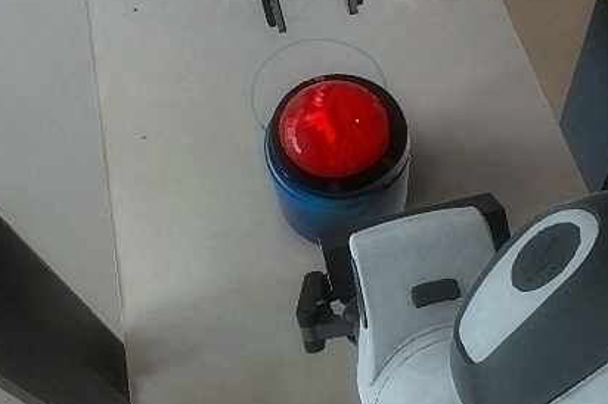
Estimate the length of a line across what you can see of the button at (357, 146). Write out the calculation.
Real size ≈ 10.6 cm
Edge pixels: (270, 176), (408, 130)
Apparent size = √((408 - 270)² + (176 - 130)²) = 145 px
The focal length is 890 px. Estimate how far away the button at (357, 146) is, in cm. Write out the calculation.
Depth = focal length × real size / apparent size = 890 × 10.6 / 145 = 65.1 cm
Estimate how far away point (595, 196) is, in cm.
33.6
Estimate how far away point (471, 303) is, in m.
0.352
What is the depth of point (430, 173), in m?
0.731
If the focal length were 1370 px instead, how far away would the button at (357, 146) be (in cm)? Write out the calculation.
Depth = focal length × real size / apparent size = 1370 × 10.6 / 145 = 100.2 cm
